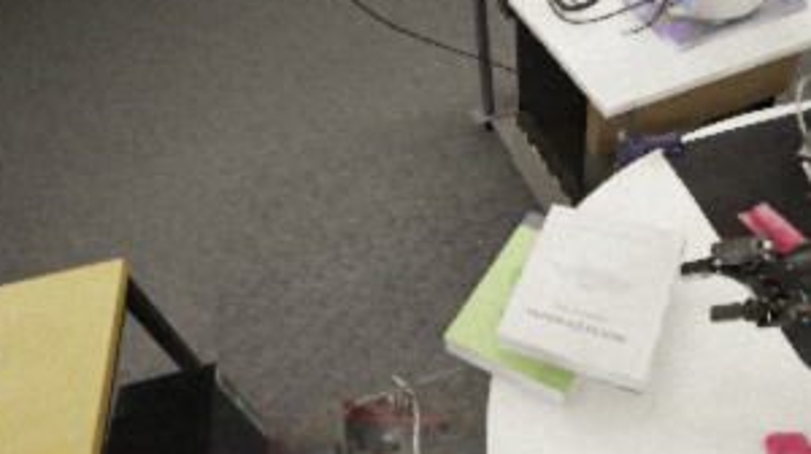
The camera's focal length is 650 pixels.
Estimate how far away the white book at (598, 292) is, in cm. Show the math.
Actual span ≈ 18.2 cm
Edge pixels: (524, 268), (664, 315)
Span in the image = sqrt((664 - 524)^2 + (315 - 268)^2) = 148 px
Distance from the camera = focal length * actual span / span in the image = 650 * 18.2 / 148 = 79.9 cm
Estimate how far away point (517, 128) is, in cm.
176.3
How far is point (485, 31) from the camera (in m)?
1.938
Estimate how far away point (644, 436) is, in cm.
79.9
